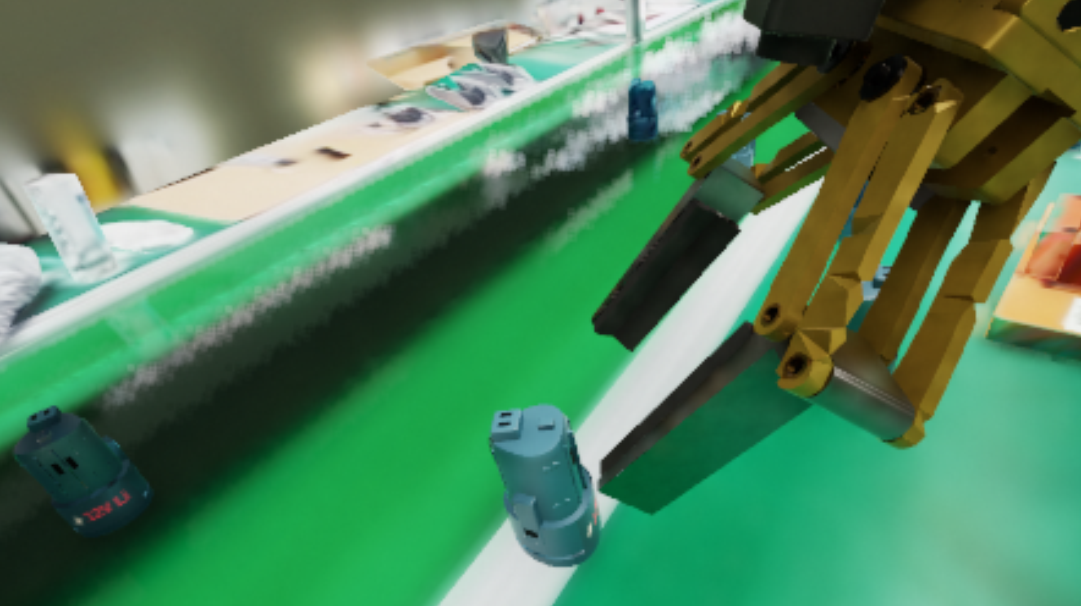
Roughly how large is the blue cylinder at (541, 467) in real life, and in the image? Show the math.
Real size ≈ 7.7 cm
Endpoints: (527, 408), (566, 566)
Apparent size = √((566 − 527)² + (566 − 408)²) = 163 px
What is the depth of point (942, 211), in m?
0.128
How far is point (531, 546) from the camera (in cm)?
26.3
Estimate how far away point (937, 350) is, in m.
0.114
